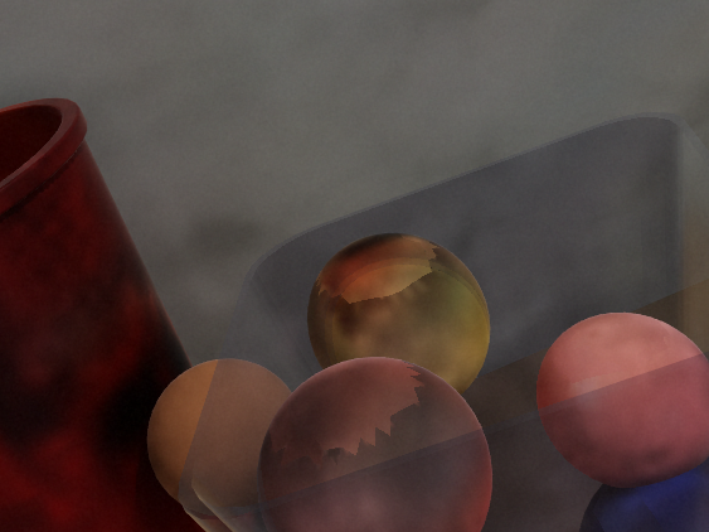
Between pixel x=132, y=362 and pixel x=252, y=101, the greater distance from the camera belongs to pixel x=252, y=101.
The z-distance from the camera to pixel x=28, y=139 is twenty-three centimetres.
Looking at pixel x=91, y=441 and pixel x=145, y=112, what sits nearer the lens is pixel x=91, y=441.
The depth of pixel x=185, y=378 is nineteen centimetres.
